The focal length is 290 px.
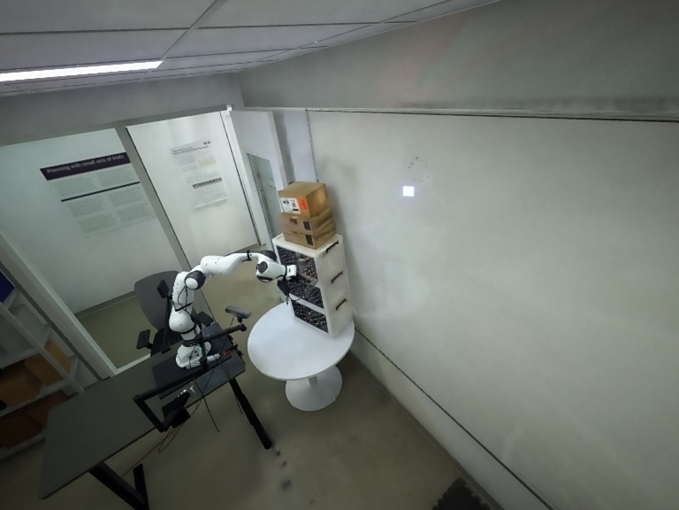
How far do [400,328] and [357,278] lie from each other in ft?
1.627

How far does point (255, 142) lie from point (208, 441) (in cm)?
261.8

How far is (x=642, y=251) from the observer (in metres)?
0.798

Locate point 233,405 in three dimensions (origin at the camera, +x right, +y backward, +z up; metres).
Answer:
(-1.007, -2.766, -1.428)

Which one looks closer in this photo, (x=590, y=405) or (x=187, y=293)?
(x=590, y=405)

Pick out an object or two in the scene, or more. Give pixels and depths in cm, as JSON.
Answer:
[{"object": "cardboard box", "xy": [299, 240], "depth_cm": 206.4}]

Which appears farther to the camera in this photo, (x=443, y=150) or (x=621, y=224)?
(x=443, y=150)

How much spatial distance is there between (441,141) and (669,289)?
83.3cm

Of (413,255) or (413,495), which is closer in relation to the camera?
(413,255)

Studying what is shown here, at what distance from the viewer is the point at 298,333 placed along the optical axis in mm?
2474

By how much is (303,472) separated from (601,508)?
180.7 cm

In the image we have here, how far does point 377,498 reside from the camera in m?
2.041

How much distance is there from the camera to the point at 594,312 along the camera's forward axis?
95.5cm

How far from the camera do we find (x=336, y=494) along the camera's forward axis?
2085 millimetres

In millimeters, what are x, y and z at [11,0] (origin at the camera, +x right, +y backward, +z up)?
(-450, -398, 348)

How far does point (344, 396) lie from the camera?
2.717 metres

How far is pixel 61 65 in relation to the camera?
995 mm

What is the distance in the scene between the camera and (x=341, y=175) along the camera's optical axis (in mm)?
1884
